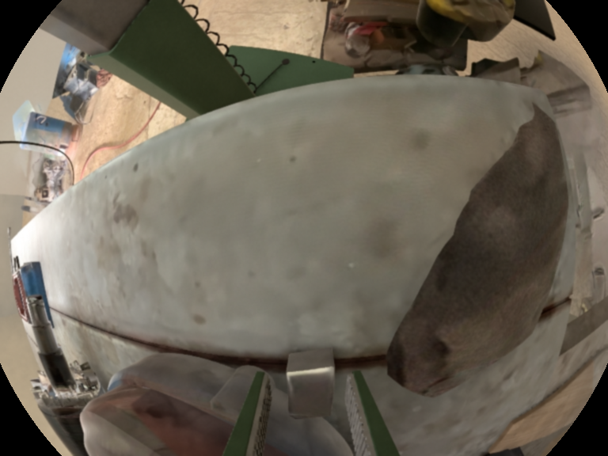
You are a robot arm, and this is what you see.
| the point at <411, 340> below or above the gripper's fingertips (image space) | Above. |
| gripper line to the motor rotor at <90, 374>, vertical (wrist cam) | Down 12.4 centimetres. |
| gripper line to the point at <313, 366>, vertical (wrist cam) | Up 1.2 centimetres. |
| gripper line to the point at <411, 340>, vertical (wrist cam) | Up 2.3 centimetres. |
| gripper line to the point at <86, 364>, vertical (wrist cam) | Down 12.3 centimetres. |
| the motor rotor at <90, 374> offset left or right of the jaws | Left 31.0 centimetres. |
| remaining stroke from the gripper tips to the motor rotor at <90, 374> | 5.7 centimetres. |
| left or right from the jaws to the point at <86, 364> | Left. |
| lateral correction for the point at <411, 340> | Right 6.2 centimetres. |
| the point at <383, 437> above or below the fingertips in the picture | Below. |
